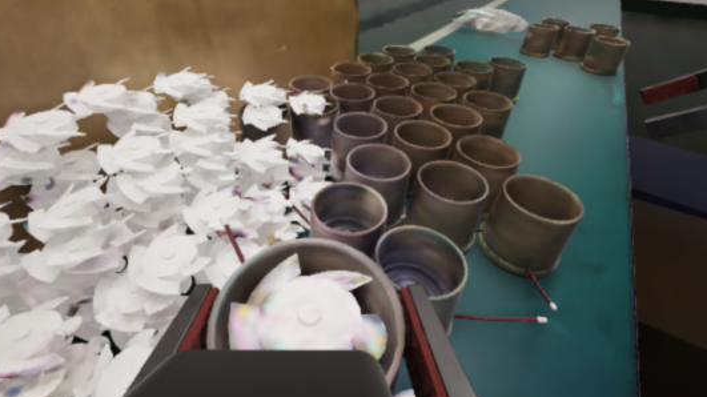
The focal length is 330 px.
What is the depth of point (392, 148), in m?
0.315
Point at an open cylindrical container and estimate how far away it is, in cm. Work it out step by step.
Location: (530, 240)
Edge pixels: (515, 275), (544, 177)
Size in the image = √((544 - 515)² + (275 - 177)²) = 102 px
Real size ≈ 8.5 cm
Distance from the camera = focal length · real size / size in the image = 330 · 8.5 / 102 = 27.5 cm
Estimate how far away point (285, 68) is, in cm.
46.8
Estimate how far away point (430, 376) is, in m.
0.077
